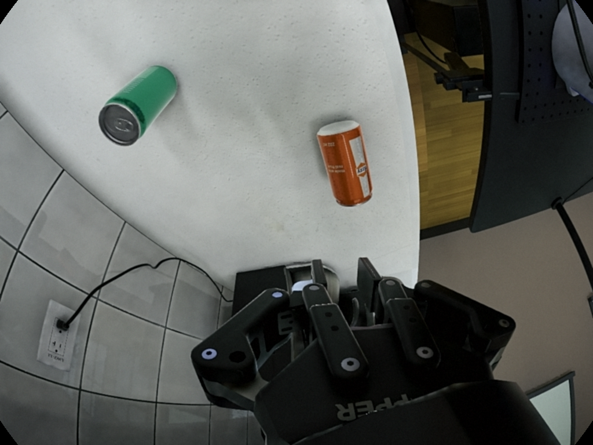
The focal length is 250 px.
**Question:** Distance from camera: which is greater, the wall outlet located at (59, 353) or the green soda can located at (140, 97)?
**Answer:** The wall outlet

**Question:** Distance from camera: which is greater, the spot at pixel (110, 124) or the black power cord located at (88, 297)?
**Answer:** The black power cord located at (88, 297)

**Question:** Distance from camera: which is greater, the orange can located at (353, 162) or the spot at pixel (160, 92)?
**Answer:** The orange can located at (353, 162)

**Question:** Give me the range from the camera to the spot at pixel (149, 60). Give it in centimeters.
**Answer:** 22.2 cm

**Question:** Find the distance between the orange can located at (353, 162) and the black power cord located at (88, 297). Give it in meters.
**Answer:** 0.489 m

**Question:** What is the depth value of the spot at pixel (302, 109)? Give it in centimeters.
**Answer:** 29.8 cm

